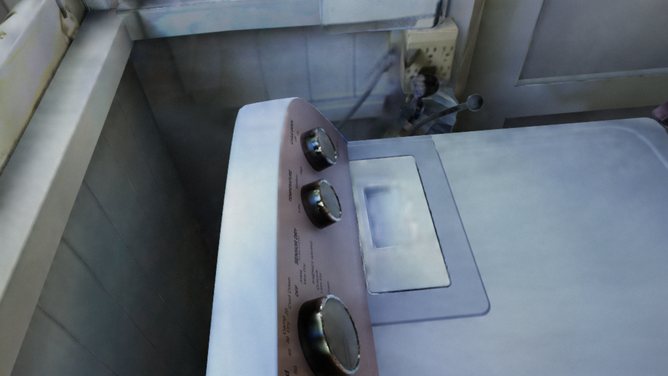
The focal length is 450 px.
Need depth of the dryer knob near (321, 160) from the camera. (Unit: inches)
20.9
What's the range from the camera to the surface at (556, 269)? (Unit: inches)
21.9
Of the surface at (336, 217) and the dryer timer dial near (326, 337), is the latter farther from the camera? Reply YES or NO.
NO
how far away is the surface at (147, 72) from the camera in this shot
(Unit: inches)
29.4
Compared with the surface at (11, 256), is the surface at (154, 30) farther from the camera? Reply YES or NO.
YES
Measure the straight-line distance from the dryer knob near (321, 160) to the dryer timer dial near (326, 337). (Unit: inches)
9.1
